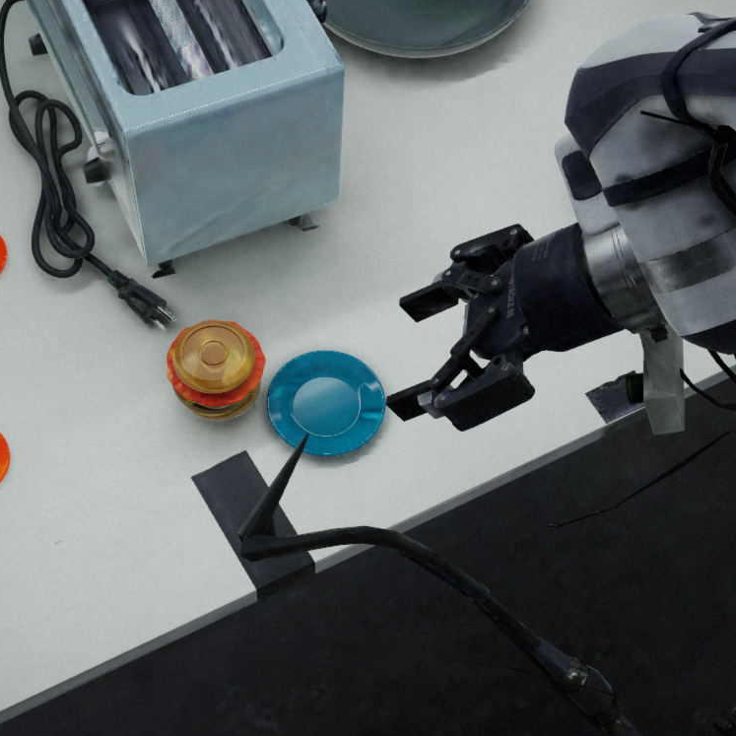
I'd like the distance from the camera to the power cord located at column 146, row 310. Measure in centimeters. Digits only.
117.4
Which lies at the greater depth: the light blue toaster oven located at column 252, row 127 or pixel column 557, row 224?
pixel column 557, row 224
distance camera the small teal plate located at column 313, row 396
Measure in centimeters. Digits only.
115.9
